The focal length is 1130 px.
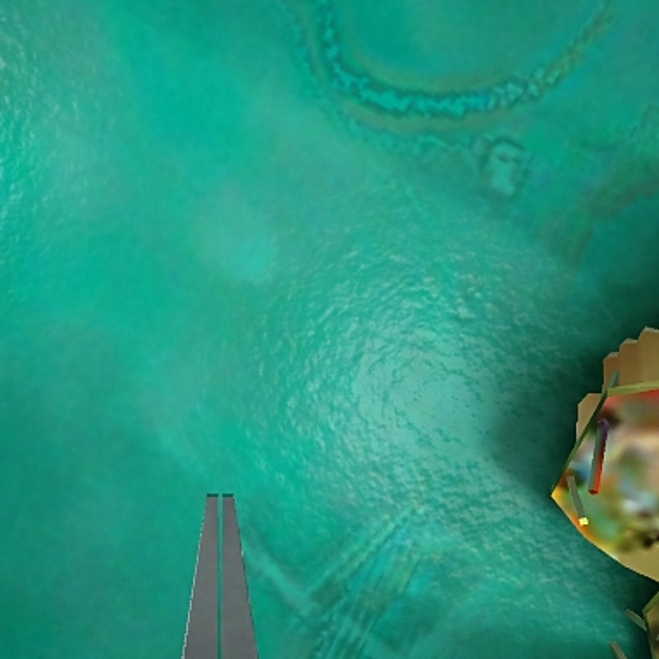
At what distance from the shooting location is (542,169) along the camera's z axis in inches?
5.28

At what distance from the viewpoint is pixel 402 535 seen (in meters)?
0.137

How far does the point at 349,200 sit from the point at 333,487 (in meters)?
0.034

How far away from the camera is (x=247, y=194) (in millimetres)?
130

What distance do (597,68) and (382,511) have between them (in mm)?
58

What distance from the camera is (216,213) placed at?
0.130 m

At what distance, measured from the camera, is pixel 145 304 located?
130 mm

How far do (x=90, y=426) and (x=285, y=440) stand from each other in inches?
0.90

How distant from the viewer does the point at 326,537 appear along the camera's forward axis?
5.33 inches

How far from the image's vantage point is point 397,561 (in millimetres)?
137

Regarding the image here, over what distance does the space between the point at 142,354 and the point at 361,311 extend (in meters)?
0.026

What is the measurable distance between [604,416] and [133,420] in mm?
52

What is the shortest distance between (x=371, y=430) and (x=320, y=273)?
2.0 cm

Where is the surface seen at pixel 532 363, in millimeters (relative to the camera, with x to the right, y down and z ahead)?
(24, 4, 136)

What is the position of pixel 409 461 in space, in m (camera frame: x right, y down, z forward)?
(0.009, 0.016, 0.136)

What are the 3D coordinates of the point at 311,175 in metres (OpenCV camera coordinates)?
(-0.002, -0.018, 0.131)

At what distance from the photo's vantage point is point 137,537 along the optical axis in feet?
0.435

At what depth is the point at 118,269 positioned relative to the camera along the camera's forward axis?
129 mm
